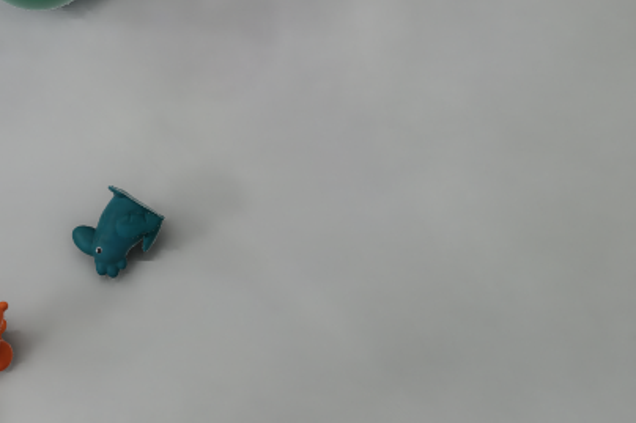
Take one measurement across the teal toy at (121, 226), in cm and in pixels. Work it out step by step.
Actual span ≈ 6.6 cm
Edge pixels: (94, 259), (141, 202)
Span in the image = √((141 − 94)² + (259 − 202)²) = 74 px
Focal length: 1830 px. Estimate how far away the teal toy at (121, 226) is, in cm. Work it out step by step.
Distance from the camera = focal length × actual span ÷ span in the image = 1830 × 6.6 ÷ 74 = 163.2 cm
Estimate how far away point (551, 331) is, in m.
1.59
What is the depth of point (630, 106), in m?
1.72
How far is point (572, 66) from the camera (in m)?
1.75
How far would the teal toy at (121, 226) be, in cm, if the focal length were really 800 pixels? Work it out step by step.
Distance from the camera = focal length × actual span ÷ span in the image = 800 × 6.6 ÷ 74 = 71.4 cm
